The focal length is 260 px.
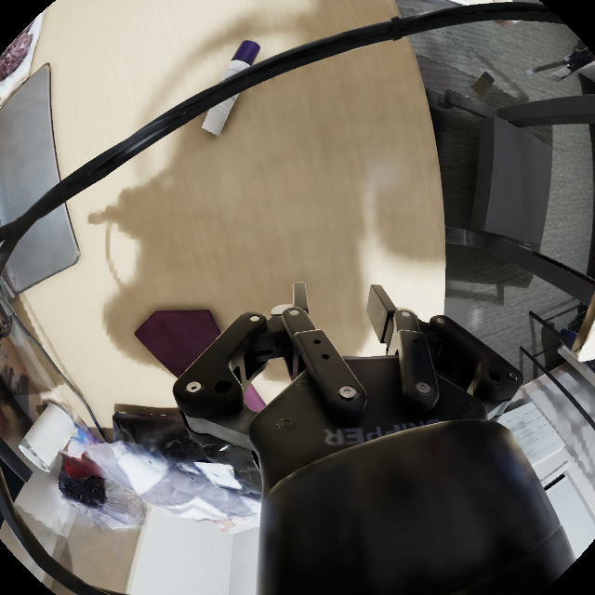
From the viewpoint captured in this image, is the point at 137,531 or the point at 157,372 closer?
the point at 157,372

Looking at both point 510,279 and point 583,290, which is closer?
point 583,290

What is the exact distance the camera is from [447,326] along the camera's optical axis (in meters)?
0.115

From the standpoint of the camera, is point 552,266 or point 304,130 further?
point 552,266

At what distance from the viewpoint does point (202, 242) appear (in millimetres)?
210

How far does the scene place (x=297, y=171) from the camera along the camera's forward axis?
7.49 inches

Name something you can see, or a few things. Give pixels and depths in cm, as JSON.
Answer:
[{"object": "white cylinder", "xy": [47, 427], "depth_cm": 24.5}]

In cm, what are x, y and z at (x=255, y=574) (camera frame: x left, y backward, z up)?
(21.7, -80.5, -141.7)

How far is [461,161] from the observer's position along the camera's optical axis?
836mm

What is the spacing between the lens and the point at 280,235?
0.211 metres

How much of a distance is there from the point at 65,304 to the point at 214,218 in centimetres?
22.0

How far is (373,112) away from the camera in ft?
0.557

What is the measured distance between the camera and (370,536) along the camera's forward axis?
0.026 meters

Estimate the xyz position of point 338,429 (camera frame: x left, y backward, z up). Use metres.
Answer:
(-0.012, -0.069, -0.038)

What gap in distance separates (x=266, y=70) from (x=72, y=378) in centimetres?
43.1

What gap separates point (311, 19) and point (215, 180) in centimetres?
16.9

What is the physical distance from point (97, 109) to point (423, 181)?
306 mm

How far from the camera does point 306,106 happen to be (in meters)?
0.168
